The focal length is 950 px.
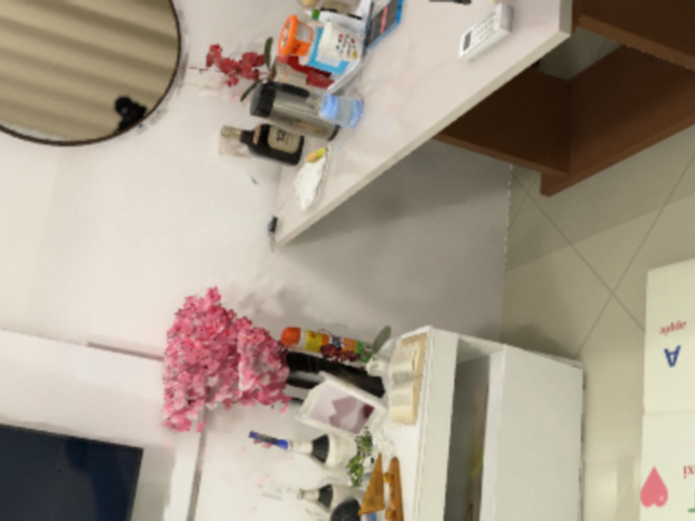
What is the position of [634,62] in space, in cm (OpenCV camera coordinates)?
(78.0, -53.9, 260.5)

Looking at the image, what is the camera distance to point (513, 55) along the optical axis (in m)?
1.648

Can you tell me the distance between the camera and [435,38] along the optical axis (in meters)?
1.975

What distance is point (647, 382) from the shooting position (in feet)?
7.568

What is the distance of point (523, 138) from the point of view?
273.6 centimetres

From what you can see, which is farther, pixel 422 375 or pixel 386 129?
pixel 422 375

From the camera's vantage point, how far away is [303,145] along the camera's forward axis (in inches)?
104.16

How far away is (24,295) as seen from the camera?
95.07 inches

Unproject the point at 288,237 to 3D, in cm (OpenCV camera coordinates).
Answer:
(-16.3, -6.3, 262.8)

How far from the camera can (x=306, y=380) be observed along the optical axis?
245.5cm

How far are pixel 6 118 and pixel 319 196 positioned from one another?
85.6 cm

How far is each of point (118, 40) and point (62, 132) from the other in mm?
330

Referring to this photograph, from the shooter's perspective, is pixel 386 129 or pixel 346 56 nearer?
pixel 386 129

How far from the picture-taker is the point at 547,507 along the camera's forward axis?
238.8 cm

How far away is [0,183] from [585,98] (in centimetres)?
164.9

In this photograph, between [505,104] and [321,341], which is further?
[505,104]

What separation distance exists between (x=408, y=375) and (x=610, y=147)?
858 mm

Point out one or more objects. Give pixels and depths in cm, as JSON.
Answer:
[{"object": "blue cased smartphone", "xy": [388, 22], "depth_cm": 222.5}, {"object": "white remote", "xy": [495, 33], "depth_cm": 167.6}]
